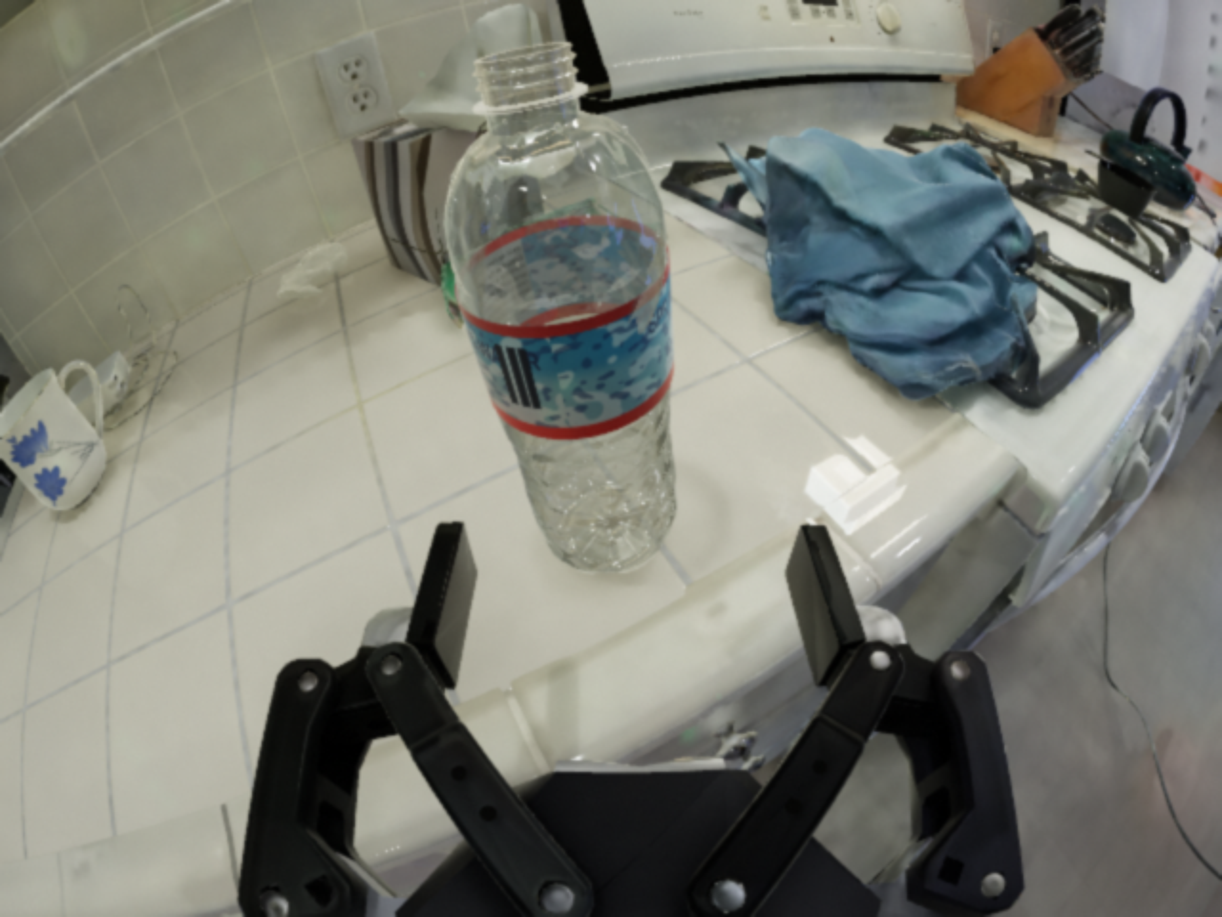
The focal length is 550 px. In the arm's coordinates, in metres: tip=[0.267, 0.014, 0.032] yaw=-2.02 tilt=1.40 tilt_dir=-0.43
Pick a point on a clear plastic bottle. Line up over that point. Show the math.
Clear plastic bottle: at (585, 247)
Spot straight below the gripper: (645, 632)
Gap right in the picture ≈ -0.003 m
Gap up in the picture ≈ 0.025 m
Picture right, in the arm's axes = (cos(yaw), sin(yaw)) = (cos(-2.02), sin(-2.02)) = (-0.434, -0.901)
Picture up, in the arm's axes = (-sin(yaw), cos(yaw)) = (0.901, -0.434)
Move = gap right × picture right + gap up × picture up = -0.003 × (-0.434, -0.901) + 0.025 × (0.901, -0.434) = (0.024, -0.008) m
Goal = tip + move = (0.267, 0.014) + (0.024, -0.008) = (0.291, 0.006) m
Length of the move = √(0.024² + (-0.008)²) = 0.025 m
Lined up already (within 0.02 m)? 0.025 ≥ 0.02, so no
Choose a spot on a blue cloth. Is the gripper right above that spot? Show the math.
Blue cloth: at (888, 291)
Spot straight below the gripper: (645, 632)
Gap right in the picture ≈ 0.167 m
Gap up in the picture ≈ 0.195 m
Picture right, in the arm's axes = (cos(yaw), sin(yaw)) = (cos(-2.02), sin(-2.02)) = (-0.434, -0.901)
Picture up, in the arm's axes = (-sin(yaw), cos(yaw)) = (0.901, -0.434)
Move = gap right × picture right + gap up × picture up = 0.167 × (-0.434, -0.901) + 0.195 × (0.901, -0.434) = (0.103, -0.235) m
Goal = tip + move = (0.267, 0.014) + (0.103, -0.235) = (0.370, -0.221) m
Length of the move = √(0.103² + (-0.235)²) = 0.257 m
Lined up (within 0.02 m)? 0.257 ≥ 0.02, so no
